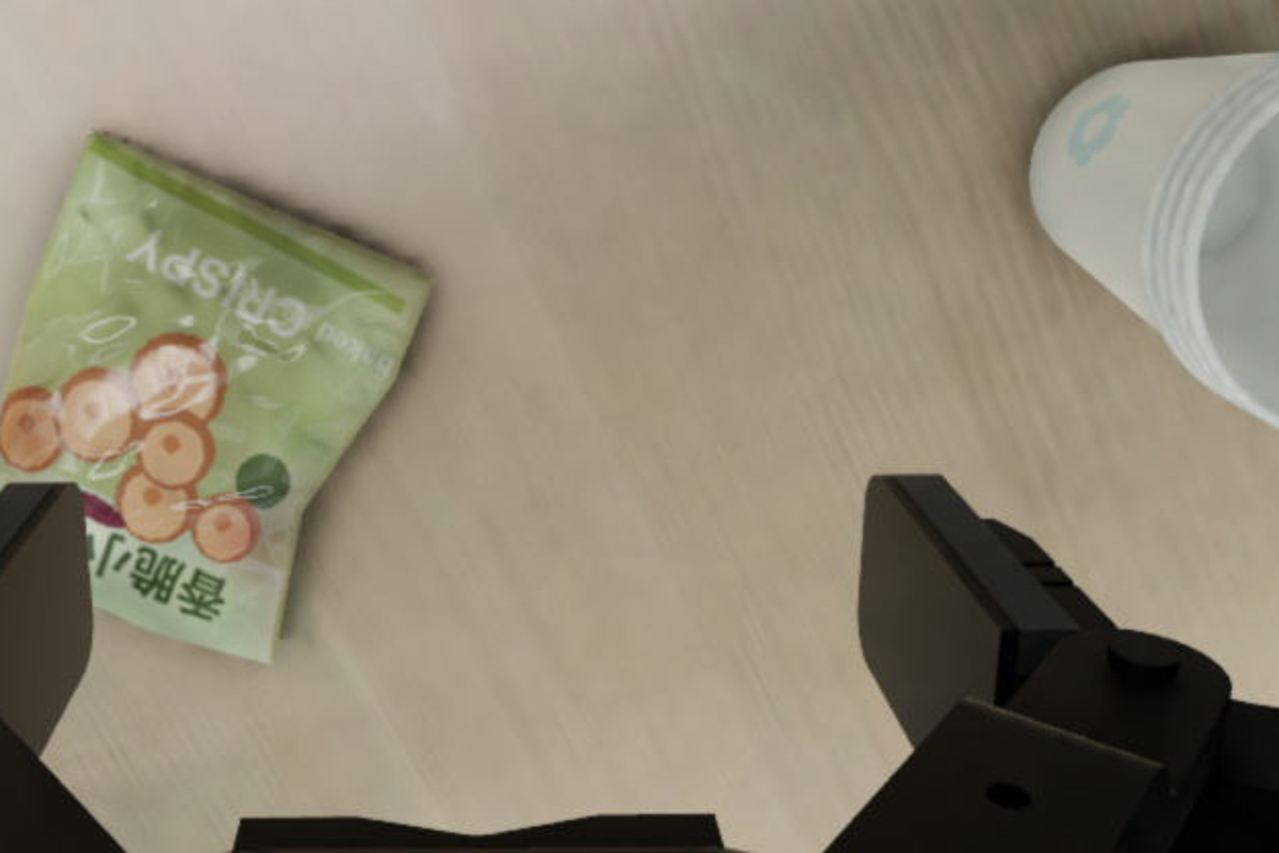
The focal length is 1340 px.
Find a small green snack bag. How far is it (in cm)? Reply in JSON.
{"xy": [208, 302], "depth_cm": 32.2}
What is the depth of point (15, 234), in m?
0.343
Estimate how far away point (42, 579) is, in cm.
13.1
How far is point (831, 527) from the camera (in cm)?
36.0
